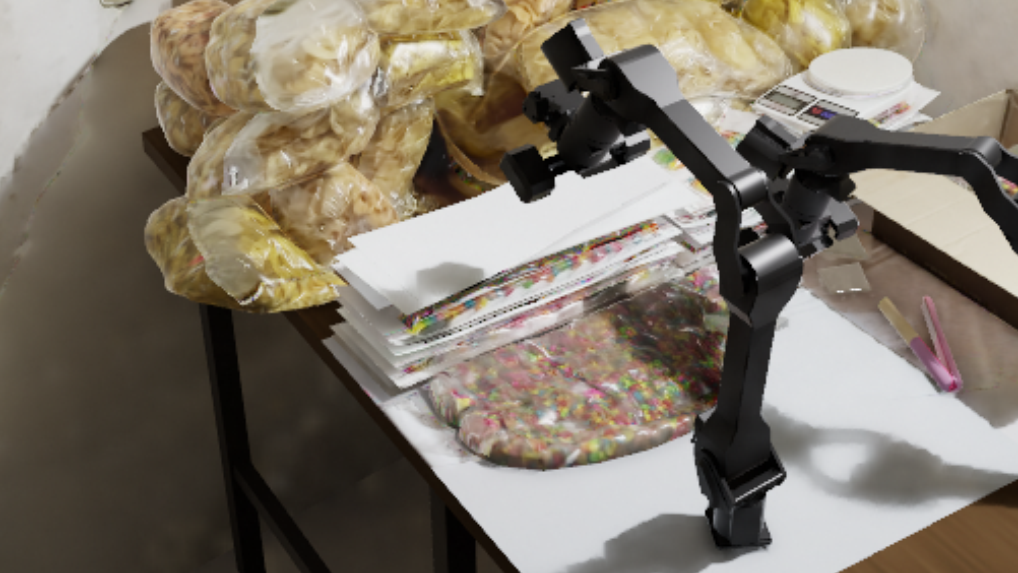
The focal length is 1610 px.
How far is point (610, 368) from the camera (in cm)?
207.7
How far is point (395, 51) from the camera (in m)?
2.322
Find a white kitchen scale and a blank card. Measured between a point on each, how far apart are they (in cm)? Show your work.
White kitchen scale: pixel (844, 88), depth ≈ 235.5 cm
Blank card: pixel (482, 250), depth ≈ 207.3 cm
Offset in the image plane ≈ 57.6 cm
Depth offset = 235.5 - 207.3 = 28.2 cm
Distance = √(offset in the image plane² + depth offset²) = √(57.6² + 28.2²) = 64.1 cm
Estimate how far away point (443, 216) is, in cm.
213.8
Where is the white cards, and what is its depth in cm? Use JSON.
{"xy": [653, 208], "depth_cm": 217.7}
